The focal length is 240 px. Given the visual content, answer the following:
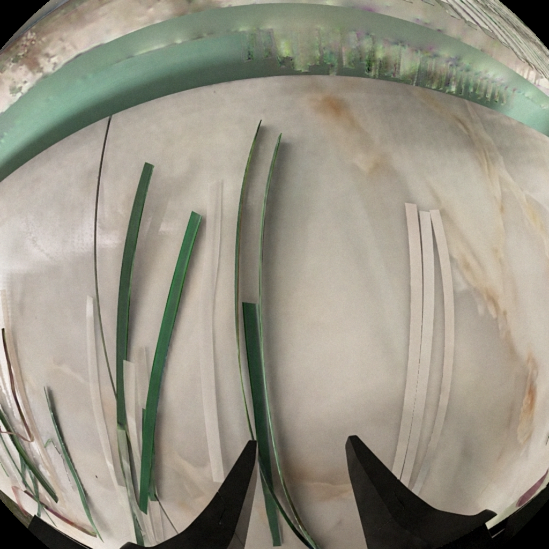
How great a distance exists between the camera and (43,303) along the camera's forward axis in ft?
0.48

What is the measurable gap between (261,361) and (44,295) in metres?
0.20

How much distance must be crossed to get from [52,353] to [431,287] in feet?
1.01

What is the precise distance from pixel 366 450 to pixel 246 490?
0.06m

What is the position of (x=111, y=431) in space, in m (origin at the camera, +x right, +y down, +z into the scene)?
(-0.135, 0.131, 0.141)

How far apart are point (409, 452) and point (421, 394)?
0.05 meters

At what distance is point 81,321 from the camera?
14.6 centimetres

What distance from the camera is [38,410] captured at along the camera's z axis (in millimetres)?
141

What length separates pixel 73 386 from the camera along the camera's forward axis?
0.14 meters

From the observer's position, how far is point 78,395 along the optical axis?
143 mm

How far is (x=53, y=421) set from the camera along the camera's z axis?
5.38 inches

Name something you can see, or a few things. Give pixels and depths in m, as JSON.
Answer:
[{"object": "white strip", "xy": [416, 297], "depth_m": 0.144}]

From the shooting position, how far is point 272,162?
14.2cm

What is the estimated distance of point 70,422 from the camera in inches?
5.55

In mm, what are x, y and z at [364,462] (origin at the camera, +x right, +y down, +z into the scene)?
(38, 80, 77)
